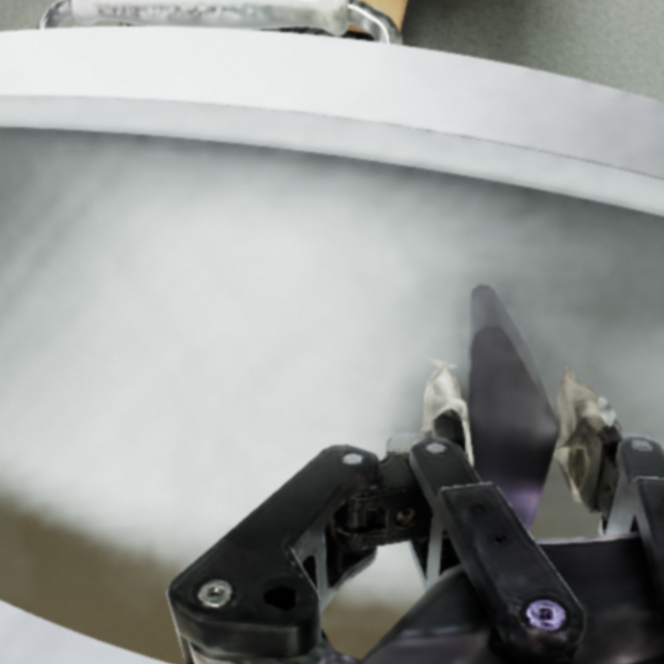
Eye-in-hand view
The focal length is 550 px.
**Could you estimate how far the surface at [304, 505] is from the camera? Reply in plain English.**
The depth of the surface at [304, 505] is 10 cm.

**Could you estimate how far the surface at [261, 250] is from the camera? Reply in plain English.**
The depth of the surface at [261, 250] is 22 cm.

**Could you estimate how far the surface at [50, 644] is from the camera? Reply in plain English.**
The depth of the surface at [50, 644] is 14 cm.

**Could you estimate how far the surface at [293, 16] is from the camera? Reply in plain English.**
The depth of the surface at [293, 16] is 15 cm.

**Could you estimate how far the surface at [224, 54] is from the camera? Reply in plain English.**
The depth of the surface at [224, 54] is 11 cm.

